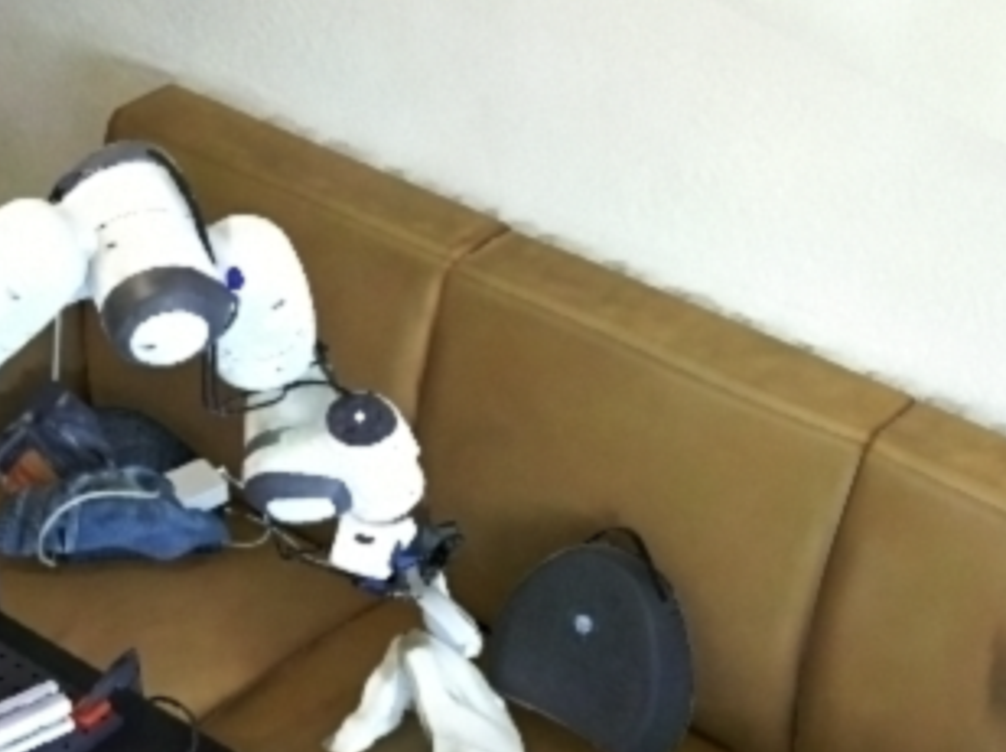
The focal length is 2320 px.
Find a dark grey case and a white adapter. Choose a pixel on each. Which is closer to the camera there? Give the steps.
Dark grey case: at (590, 652), depth ≈ 268.5 cm
White adapter: at (200, 489), depth ≈ 300.5 cm
Comparison: 268.5 < 300.5
Answer: dark grey case
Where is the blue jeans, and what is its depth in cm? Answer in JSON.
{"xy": [73, 450], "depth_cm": 304.5}
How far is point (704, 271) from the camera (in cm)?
275.8
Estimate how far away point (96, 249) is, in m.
2.015
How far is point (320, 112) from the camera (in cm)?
305.5
